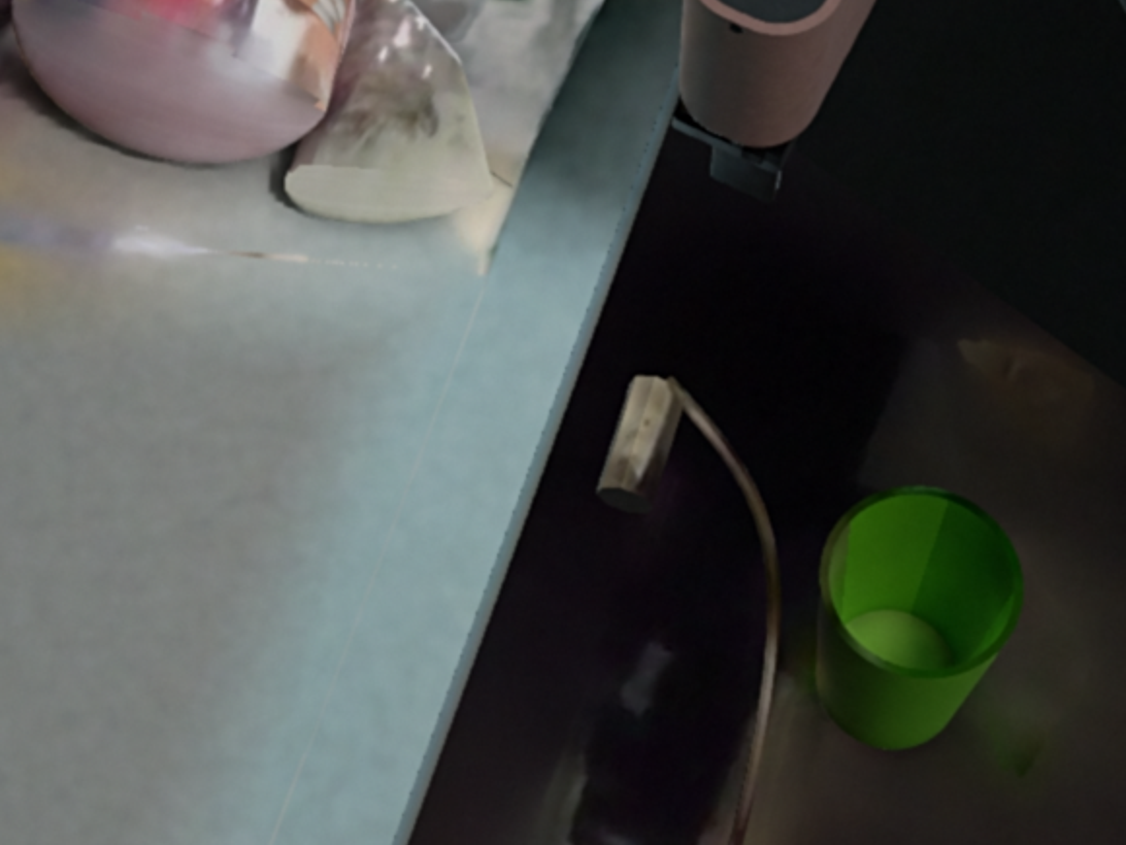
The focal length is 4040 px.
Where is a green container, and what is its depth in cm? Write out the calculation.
Pixel: (921, 570)
Edges: (817, 614), (1017, 621)
Span in pixels = √((1017 − 817)² + (621 − 614)²) = 200 px
Actual span ≈ 8.6 cm
Distance = focal length × actual span / span in pixels = 4040 × 8.6 / 200 = 173.7 cm
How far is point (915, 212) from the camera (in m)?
2.26
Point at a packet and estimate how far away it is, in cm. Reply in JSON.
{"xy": [239, 43], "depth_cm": 142.4}
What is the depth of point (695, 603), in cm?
188.8
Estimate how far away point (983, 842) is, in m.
1.83
